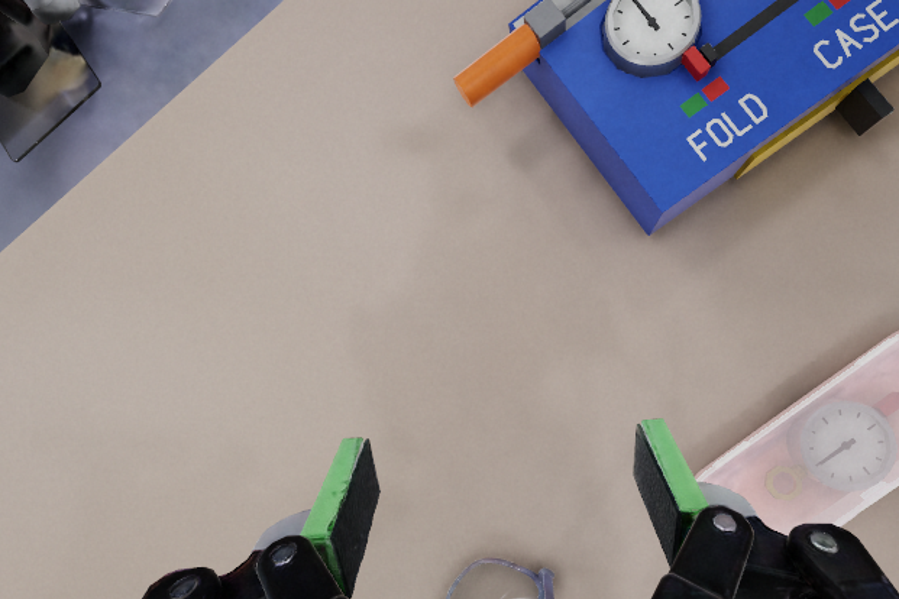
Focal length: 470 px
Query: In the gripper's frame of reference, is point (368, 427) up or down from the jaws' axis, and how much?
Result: Down: 80 mm
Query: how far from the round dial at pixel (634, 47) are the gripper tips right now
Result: 203 mm
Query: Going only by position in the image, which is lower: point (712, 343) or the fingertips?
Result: The fingertips
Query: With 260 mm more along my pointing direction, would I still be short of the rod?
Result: No
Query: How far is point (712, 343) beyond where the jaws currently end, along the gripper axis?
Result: 108 mm
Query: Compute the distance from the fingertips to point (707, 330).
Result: 165 mm
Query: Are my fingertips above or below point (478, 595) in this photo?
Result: Above
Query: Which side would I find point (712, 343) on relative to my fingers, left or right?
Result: Right
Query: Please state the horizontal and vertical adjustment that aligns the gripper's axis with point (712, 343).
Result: Right: 122 mm; down: 23 mm
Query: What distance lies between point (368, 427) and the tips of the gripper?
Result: 161 mm
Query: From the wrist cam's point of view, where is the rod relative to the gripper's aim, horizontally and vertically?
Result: Right: 6 mm; up: 119 mm
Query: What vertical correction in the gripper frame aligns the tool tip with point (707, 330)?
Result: Down: 17 mm
